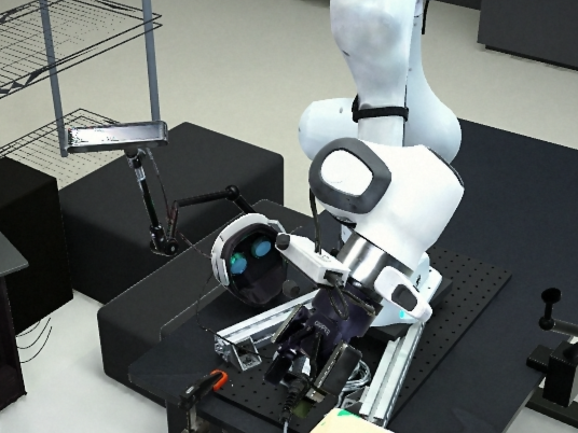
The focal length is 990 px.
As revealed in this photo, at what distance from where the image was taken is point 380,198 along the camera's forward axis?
1.163 metres

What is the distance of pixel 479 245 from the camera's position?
6.692 feet

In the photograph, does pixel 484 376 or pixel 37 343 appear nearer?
pixel 484 376

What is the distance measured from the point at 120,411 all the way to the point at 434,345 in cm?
116.8

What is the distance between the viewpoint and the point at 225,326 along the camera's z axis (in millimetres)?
1805

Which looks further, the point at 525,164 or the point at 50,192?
the point at 50,192

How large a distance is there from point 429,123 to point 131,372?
2.168 feet

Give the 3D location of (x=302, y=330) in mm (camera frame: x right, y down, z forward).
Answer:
(16, 138, 1202)

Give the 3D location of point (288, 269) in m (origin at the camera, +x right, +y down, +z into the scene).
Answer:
(-0.001, 0.106, 1.962)

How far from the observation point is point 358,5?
123.4cm

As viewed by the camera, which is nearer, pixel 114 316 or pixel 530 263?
pixel 530 263

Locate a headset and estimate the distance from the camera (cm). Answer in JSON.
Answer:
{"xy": [248, 279], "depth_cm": 184.5}

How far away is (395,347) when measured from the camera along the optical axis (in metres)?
1.676

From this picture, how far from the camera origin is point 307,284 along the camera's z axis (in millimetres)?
1919

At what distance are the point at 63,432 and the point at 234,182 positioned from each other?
0.931m

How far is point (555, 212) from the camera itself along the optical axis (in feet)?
7.046

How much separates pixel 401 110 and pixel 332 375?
38.4cm

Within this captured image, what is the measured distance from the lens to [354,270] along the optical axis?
1150 millimetres
